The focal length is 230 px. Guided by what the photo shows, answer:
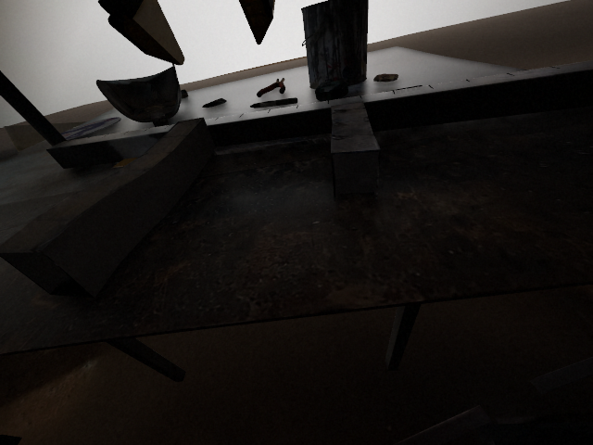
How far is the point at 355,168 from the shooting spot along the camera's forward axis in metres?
0.301

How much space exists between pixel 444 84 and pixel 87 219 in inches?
18.85

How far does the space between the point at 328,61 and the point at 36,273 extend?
0.723 m

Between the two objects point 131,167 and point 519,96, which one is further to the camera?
point 519,96

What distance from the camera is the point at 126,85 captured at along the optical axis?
85.2 centimetres

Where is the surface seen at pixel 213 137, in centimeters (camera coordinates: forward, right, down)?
(41.3, -15.2, -15.5)

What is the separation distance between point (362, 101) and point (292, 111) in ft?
0.368

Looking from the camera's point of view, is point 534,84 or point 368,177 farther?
point 534,84

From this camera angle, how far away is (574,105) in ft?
1.019

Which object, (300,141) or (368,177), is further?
(300,141)

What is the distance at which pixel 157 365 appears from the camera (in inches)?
35.67

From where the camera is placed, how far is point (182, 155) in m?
0.331

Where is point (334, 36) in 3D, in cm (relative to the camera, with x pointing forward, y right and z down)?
(58.6, 10.0, -48.3)

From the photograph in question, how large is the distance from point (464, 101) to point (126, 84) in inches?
42.76

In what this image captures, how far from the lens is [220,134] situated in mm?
408

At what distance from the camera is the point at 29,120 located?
0.628m

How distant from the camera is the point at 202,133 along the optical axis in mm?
381
